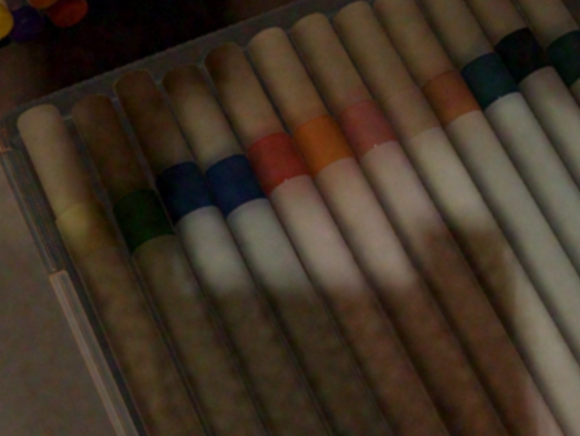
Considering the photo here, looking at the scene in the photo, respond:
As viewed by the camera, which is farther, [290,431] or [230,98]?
[230,98]

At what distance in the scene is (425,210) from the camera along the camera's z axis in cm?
24.5

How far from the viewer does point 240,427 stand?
22.3cm

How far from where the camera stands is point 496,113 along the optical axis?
25.8 cm

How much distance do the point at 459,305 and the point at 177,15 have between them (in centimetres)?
10.1

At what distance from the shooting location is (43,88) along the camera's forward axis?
262 mm

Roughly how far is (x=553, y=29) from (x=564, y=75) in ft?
0.038

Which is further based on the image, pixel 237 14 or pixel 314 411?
pixel 237 14

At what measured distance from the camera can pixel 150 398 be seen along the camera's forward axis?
0.224 metres

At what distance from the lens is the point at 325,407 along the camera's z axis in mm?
228

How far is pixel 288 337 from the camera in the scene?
23.4cm

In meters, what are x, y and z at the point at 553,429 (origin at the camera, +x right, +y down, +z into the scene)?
(0.055, 0.044, 0.228)

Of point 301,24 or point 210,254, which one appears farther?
point 301,24

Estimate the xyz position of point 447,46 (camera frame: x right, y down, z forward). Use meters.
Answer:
(0.038, -0.042, 0.267)

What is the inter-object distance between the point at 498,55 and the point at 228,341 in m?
0.095

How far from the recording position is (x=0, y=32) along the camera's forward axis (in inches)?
9.96
